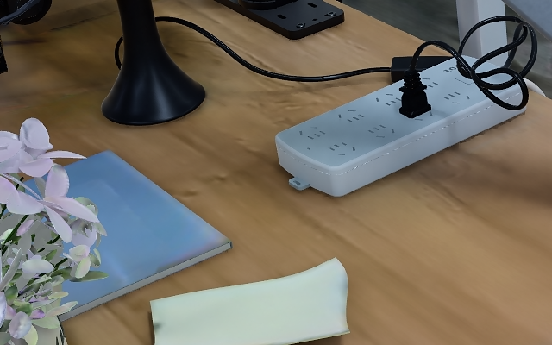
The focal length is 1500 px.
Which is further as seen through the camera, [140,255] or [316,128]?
[316,128]

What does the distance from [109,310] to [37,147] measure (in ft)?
0.568

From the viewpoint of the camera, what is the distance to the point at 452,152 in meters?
1.311

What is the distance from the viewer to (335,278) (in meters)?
1.124

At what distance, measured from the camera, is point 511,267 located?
113.9cm

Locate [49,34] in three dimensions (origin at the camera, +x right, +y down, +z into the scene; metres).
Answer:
(-0.251, -0.153, 1.664)

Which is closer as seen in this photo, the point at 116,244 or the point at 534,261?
the point at 534,261

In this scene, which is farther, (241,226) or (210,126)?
(210,126)

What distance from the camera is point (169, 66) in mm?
1446

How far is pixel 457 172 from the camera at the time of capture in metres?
1.278

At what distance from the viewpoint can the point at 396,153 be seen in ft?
4.196

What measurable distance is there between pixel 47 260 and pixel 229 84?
0.501 metres

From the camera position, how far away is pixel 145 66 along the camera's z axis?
4.700ft

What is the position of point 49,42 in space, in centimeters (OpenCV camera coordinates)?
(-24.8, -14.2, 164.4)

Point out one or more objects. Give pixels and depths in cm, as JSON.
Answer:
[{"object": "black power plug", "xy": [413, 91], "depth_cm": 129.9}, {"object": "table lamp", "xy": [141, 93], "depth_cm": 143.4}]

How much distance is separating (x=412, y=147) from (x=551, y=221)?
0.153 meters

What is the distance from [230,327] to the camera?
1.094 m

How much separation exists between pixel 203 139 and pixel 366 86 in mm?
172
